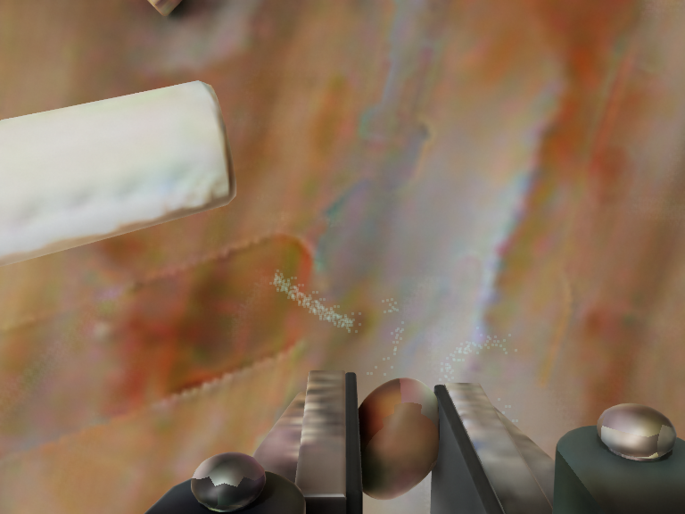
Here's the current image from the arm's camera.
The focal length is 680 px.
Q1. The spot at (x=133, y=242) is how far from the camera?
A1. 0.177 m.

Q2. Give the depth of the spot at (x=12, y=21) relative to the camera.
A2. 0.165 m.

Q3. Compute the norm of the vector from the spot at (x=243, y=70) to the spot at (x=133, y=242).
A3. 0.053 m.

